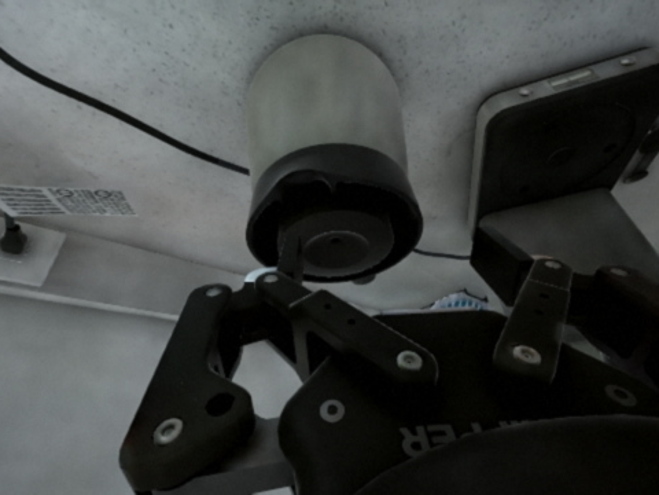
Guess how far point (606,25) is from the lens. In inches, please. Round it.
Maybe 11 inches.
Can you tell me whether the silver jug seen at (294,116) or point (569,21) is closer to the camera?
Going with the silver jug seen at (294,116).
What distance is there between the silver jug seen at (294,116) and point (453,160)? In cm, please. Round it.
26 centimeters or so.
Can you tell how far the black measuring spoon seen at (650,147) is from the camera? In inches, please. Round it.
Somewhere near 16 inches.
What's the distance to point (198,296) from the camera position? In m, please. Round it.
The camera is 0.10 meters from point (198,296).
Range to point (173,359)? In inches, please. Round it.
Close to 3 inches.
